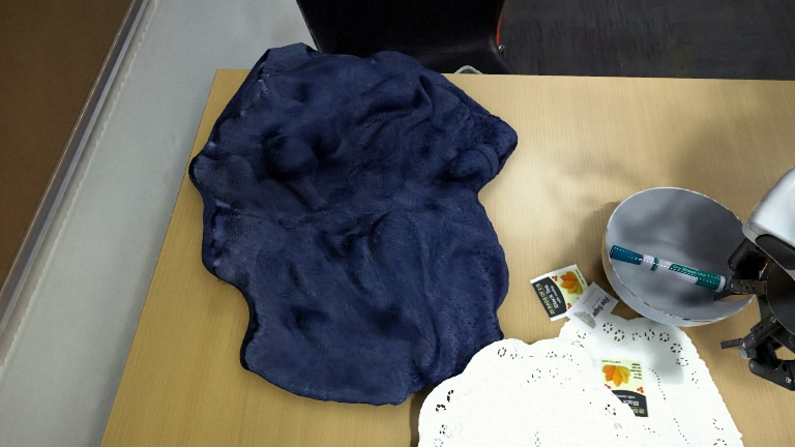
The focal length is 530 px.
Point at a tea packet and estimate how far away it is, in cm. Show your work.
Position in the image: (552, 289)
Opposite edges: (541, 302), (584, 279)
Size in the image = sqrt((584 - 541)**2 + (302 - 279)**2) = 49 px
Physical size ~ 6.4 cm
Distance = focal length * physical size / size in the image = 530 * 6.4 / 49 = 69.2 cm
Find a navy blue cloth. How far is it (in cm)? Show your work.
Position in the image: (364, 190)
Opposite edges: (203, 216), (495, 233)
Size in the image = sqrt((495 - 203)**2 + (233 - 216)**2) = 292 px
Physical size ~ 37.2 cm
Distance = focal length * physical size / size in the image = 530 * 37.2 / 292 = 67.5 cm
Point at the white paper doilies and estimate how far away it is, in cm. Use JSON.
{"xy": [677, 386], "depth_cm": 59.8}
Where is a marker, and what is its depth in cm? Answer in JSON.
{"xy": [720, 281], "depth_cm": 62.1}
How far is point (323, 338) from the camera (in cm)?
59.6
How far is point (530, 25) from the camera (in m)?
1.932
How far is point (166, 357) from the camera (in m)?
0.637
